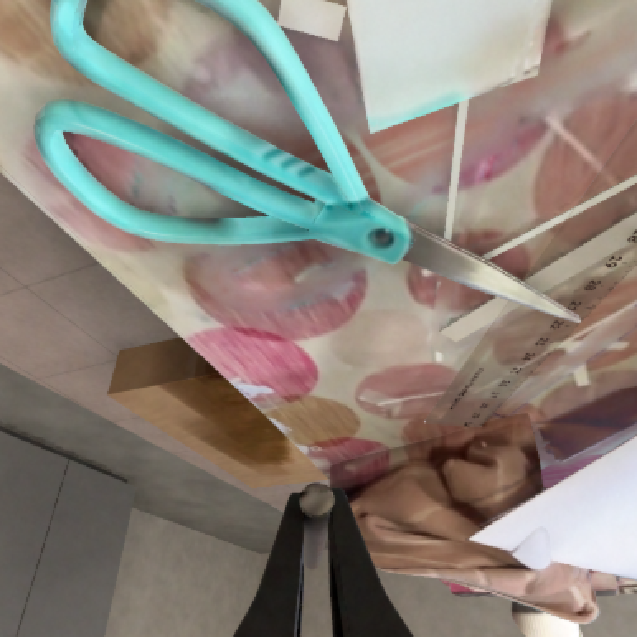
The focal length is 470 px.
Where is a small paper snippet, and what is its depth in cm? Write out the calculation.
Position in the image: (307, 7)
Opposite edges: (280, 6), (341, 23)
Size in the image = √((341 - 280)² + (23 - 6)²) = 63 px
True size ≈ 1.2 cm
Distance = focal length × true size / size in the image = 470 × 1.2 / 63 = 9.0 cm
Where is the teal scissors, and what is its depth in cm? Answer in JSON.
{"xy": [337, 223], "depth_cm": 12.4}
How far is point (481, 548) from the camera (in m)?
0.26
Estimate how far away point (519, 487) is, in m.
0.23
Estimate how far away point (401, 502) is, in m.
0.27
